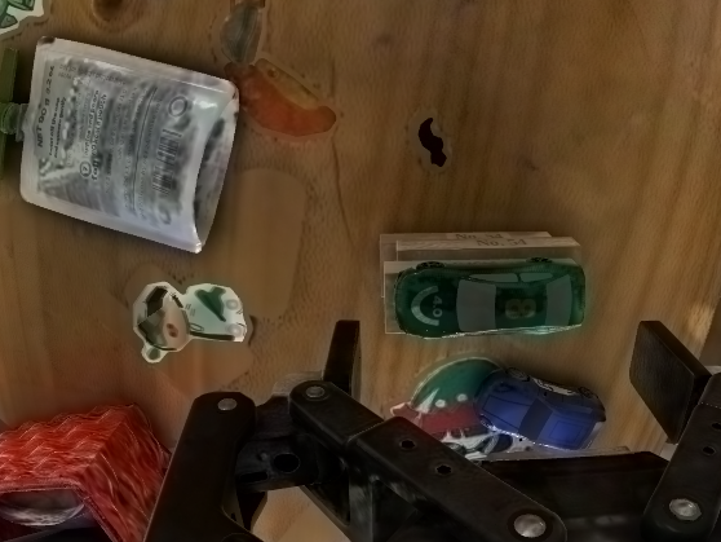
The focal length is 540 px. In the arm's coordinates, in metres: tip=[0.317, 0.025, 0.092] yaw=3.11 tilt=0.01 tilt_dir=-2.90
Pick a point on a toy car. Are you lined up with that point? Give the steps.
Toy car: pixel (505, 291)
Going straight down, the gripper lands at: (489, 313)
Gap right in the picture: about 0.006 m
Gap up in the picture: about 0.008 m
Picture right, in the arm's axes = (cos(yaw), sin(yaw)) = (cos(3.11), sin(3.11)) = (-1.000, 0.032)
Picture up, in the arm's axes = (-sin(yaw), cos(yaw)) = (-0.032, -1.000)
Move = gap right * picture right + gap up * picture up = 0.006 * (-1.000, 0.032) + 0.008 * (-0.032, -1.000) = (-0.006, -0.008) m
Target = tip + move = (0.317, 0.025) + (-0.006, -0.008) = (0.311, 0.017) m
Distance to move = sqrt((-0.006)^2 + (-0.008)^2) = 0.010 m
Lined up (within 0.02 m)? 0.010 < 0.02, so yes
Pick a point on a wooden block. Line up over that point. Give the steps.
Wooden block: pixel (449, 250)
Going straight down, the gripper lands at: (489, 313)
Gap right in the picture: about -0.011 m
Gap up in the picture: about 0.013 m
Picture right, in the arm's axes = (cos(yaw), sin(yaw)) = (cos(3.11), sin(3.11)) = (-1.000, 0.032)
Picture up, in the arm's axes = (-sin(yaw), cos(yaw)) = (-0.032, -1.000)
Move = gap right * picture right + gap up * picture up = -0.011 * (-1.000, 0.032) + 0.013 * (-0.032, -1.000) = (0.011, -0.013) m
Target = tip + move = (0.317, 0.025) + (0.011, -0.013) = (0.328, 0.012) m
Distance to move = sqrt(0.011^2 + (-0.013)^2) = 0.017 m
Lined up to begin with (within 0.02 m)? 0.017 < 0.02, so yes
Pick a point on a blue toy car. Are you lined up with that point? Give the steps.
Blue toy car: pixel (564, 421)
Going straight down, the gripper lands at: (489, 313)
Gap right in the picture: about 0.050 m
Gap up in the picture: about -0.074 m
Picture right, in the arm's axes = (cos(yaw), sin(yaw)) = (cos(3.11), sin(3.11)) = (-1.000, 0.032)
Picture up, in the arm's axes = (-sin(yaw), cos(yaw)) = (-0.032, -1.000)
Move = gap right * picture right + gap up * picture up = 0.050 * (-1.000, 0.032) + (-0.074) * (-0.032, -1.000) = (-0.048, 0.076) m
Target = tip + move = (0.317, 0.025) + (-0.048, 0.076) = (0.269, 0.101) m
Distance to move = sqrt((-0.048)^2 + 0.076^2) = 0.090 m
Lined up (within 0.02 m)? 0.090 >= 0.02, so no
